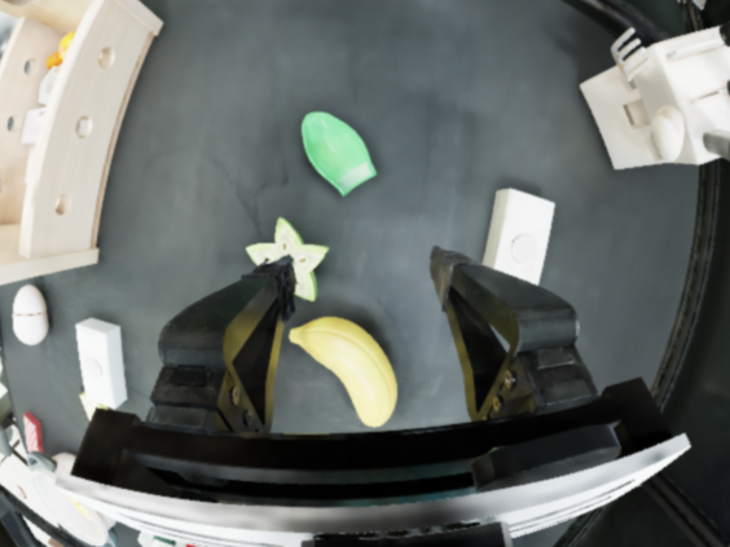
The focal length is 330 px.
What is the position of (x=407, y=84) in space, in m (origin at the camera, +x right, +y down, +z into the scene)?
(0.029, -0.127, 0.197)

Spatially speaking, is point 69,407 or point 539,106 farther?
point 69,407

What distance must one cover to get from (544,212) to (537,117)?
76 millimetres

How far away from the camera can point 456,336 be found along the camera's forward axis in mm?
123

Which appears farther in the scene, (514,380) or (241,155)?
(241,155)

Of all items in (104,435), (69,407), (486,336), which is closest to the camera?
(104,435)

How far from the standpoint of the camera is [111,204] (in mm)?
201

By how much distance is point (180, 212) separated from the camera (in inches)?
8.06

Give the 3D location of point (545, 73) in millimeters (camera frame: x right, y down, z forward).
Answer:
(140, -154, 197)

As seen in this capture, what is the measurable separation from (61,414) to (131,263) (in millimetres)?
221

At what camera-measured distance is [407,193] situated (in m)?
0.21

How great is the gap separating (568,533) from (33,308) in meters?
0.63

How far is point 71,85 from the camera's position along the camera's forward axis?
123 mm

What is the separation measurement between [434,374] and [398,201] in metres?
0.12

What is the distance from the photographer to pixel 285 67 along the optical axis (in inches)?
7.56

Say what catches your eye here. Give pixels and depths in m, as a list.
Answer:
- cream oval knob (667,127): 0.115 m
- green husk leaf (334,148): 0.200 m
- wooden container (4,251): 0.122 m
- red strip (29,418): 0.219 m
- yellow toy banana (368,382): 0.194 m

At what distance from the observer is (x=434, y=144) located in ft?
0.67

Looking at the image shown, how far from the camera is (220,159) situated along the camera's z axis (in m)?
0.20
